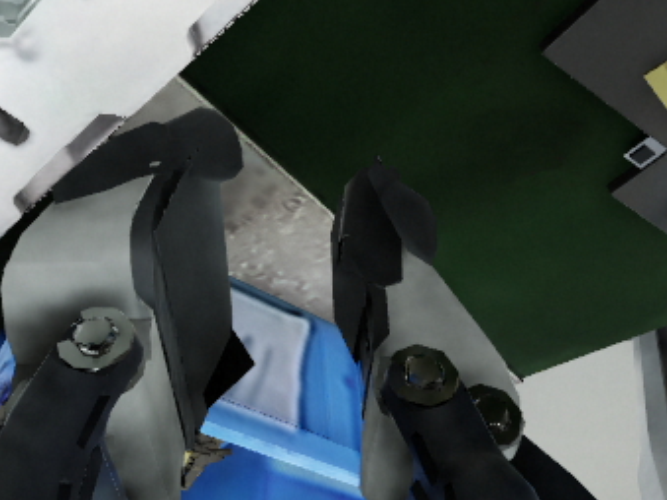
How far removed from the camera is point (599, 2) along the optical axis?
0.15 meters

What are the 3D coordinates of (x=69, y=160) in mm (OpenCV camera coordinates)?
(-72, -24, 169)

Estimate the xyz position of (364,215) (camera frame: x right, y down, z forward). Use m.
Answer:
(0.005, -0.006, 0.113)

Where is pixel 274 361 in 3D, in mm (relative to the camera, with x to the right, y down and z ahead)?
(-19, 35, 205)

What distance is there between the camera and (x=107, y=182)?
0.09 metres

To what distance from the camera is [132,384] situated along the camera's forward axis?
7.7 centimetres

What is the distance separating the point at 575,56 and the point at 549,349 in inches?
5.27

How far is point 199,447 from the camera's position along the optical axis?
0.914 ft

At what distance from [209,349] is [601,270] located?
15.4 cm

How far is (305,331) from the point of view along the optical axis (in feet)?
0.74

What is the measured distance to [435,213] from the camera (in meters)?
0.20

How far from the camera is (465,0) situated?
0.15m

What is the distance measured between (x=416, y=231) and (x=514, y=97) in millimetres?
83

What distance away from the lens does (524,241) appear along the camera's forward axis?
21.1 centimetres

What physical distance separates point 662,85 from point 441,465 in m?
0.13

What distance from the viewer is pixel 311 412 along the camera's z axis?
20.2 centimetres
